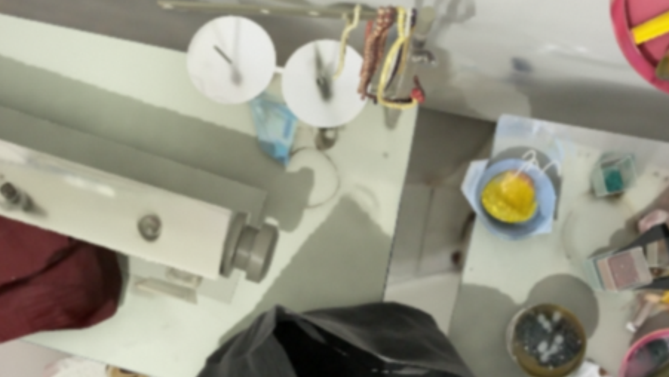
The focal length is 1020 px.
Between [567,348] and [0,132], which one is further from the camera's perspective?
[0,132]

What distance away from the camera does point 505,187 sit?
150.5cm

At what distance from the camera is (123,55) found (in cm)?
153.7

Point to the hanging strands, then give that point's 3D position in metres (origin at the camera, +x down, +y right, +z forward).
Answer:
(373, 60), at (-0.136, 0.041, 1.085)

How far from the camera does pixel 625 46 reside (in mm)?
1017

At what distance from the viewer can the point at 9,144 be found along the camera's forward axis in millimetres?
1303

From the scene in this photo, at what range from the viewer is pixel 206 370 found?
139.3cm

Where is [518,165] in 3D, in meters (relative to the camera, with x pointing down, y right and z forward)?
(-0.034, 0.268, 1.494)

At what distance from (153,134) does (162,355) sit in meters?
0.33

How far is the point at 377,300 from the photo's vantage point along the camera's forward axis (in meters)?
1.50

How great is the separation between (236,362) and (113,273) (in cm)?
27.3

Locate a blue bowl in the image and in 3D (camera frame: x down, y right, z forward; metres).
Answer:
[545,224], at (0.053, 0.305, 1.480)

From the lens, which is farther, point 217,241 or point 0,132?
point 0,132

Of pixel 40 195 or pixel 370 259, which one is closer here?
pixel 40 195

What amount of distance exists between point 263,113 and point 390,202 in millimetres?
231

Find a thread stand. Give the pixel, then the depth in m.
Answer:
(215, 63), 1.453 m

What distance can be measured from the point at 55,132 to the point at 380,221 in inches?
19.69

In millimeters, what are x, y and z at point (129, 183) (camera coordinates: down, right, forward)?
(-7, -261, 1303)

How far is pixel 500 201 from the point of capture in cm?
150.3

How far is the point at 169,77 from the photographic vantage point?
1.53 meters
